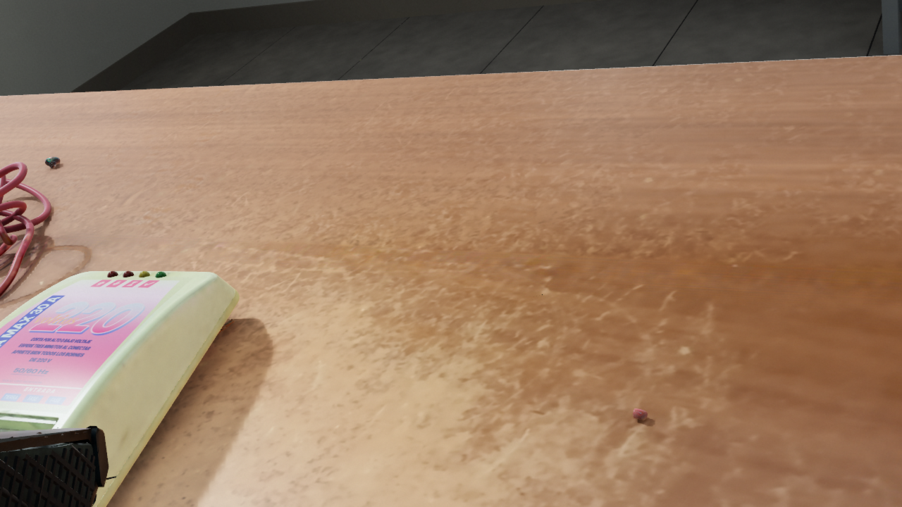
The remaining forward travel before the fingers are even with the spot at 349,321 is 27.5cm.
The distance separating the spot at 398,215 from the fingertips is 35.0cm.
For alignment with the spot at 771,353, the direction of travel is right.
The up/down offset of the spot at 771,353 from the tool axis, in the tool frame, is 6.7cm down.
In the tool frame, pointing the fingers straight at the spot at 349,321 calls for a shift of 4.8cm left and 8.3cm down.
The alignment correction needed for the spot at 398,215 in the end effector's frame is 3.2cm left and 5.6cm down.
